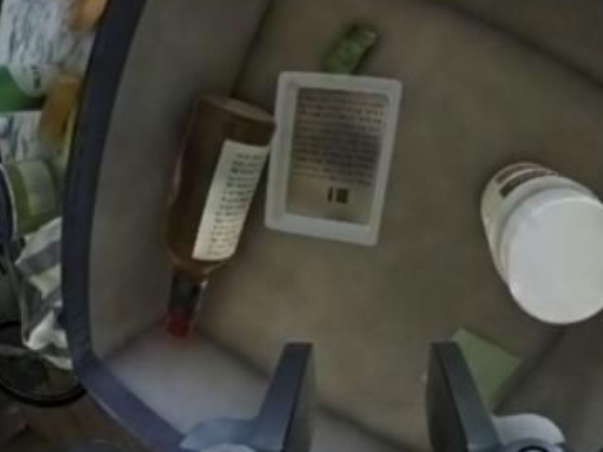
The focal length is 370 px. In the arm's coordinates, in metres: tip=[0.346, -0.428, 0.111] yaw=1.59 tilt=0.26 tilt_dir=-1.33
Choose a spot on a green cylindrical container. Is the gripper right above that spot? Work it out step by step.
Green cylindrical container: pixel (38, 196)
Spot straight below the gripper: (423, 228)
Error right in the image ≈ -0.373 m
Error up in the image ≈ 0.011 m
Image right, in the arm's axes = (cos(yaw), sin(yaw)) = (cos(1.59), sin(1.59)) = (-0.019, 1.000)
Image up, in the arm's axes = (-sin(yaw), cos(yaw)) = (-1.000, -0.019)
Move = error right × image right + error up × image up = -0.373 × (-0.019, 1.000) + 0.011 × (-1.000, -0.019) = (-0.004, -0.373) m
Target = tip + move = (0.346, -0.428) + (-0.004, -0.373) = (0.342, -0.801) m
Distance to move = √((-0.004)² + (-0.373)²) = 0.373 m
Lined up (within 0.02 m)? 0.373 ≥ 0.02, so no
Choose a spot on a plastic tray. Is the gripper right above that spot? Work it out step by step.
Plastic tray: pixel (338, 120)
Spot straight below the gripper: (423, 228)
Error right in the image ≈ -0.052 m
Error up in the image ≈ 0.063 m
Image right, in the arm's axes = (cos(yaw), sin(yaw)) = (cos(1.59), sin(1.59)) = (-0.019, 1.000)
Image up, in the arm's axes = (-sin(yaw), cos(yaw)) = (-1.000, -0.019)
Move = error right × image right + error up × image up = -0.052 × (-0.019, 1.000) + 0.063 × (-1.000, -0.019) = (-0.062, -0.053) m
Target = tip + move = (0.346, -0.428) + (-0.062, -0.053) = (0.284, -0.481) m
Distance to move = √((-0.062)² + (-0.053)²) = 0.082 m
Lined up (within 0.02 m)? 0.082 ≥ 0.02, so no
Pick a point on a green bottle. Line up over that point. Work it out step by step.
Green bottle: pixel (24, 93)
Spot straight below the gripper: (423, 228)
Error right in the image ≈ -0.355 m
Error up in the image ≈ 0.115 m
Image right, in the arm's axes = (cos(yaw), sin(yaw)) = (cos(1.59), sin(1.59)) = (-0.019, 1.000)
Image up, in the arm's axes = (-sin(yaw), cos(yaw)) = (-1.000, -0.019)
Move = error right × image right + error up × image up = -0.355 × (-0.019, 1.000) + 0.115 × (-1.000, -0.019) = (-0.108, -0.357) m
Target = tip + move = (0.346, -0.428) + (-0.108, -0.357) = (0.238, -0.785) m
Distance to move = √((-0.108)² + (-0.357)²) = 0.373 m
Lined up before moving (within 0.02 m)? 0.373 ≥ 0.02, so no
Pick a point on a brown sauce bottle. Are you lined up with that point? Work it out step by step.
Brown sauce bottle: pixel (236, 129)
Spot straight below the gripper: (423, 228)
Error right in the image ≈ -0.095 m
Error up in the image ≈ 0.059 m
Image right, in the arm's axes = (cos(yaw), sin(yaw)) = (cos(1.59), sin(1.59)) = (-0.019, 1.000)
Image up, in the arm's axes = (-sin(yaw), cos(yaw)) = (-1.000, -0.019)
Move = error right × image right + error up × image up = -0.095 × (-0.019, 1.000) + 0.059 × (-1.000, -0.019) = (-0.057, -0.096) m
Target = tip + move = (0.346, -0.428) + (-0.057, -0.096) = (0.289, -0.524) m
Distance to move = √((-0.057)² + (-0.096)²) = 0.112 m
Lined up (within 0.02 m)? 0.112 ≥ 0.02, so no
